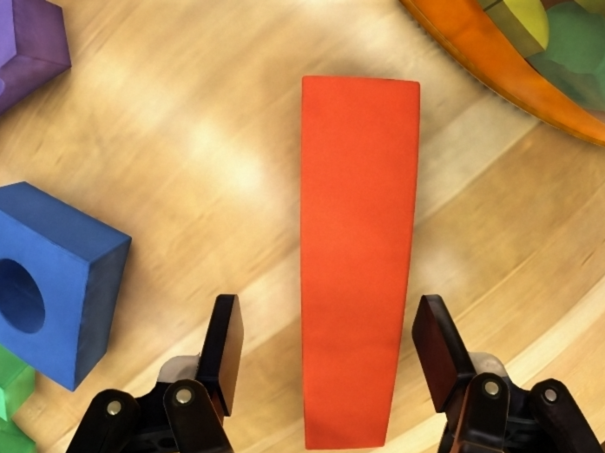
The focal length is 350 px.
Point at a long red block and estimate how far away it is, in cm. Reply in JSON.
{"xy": [338, 133], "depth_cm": 9.9}
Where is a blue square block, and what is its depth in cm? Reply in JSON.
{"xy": [71, 298], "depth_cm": 11.7}
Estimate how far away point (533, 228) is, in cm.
14.5
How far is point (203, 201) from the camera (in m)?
0.143
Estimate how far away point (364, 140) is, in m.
0.100
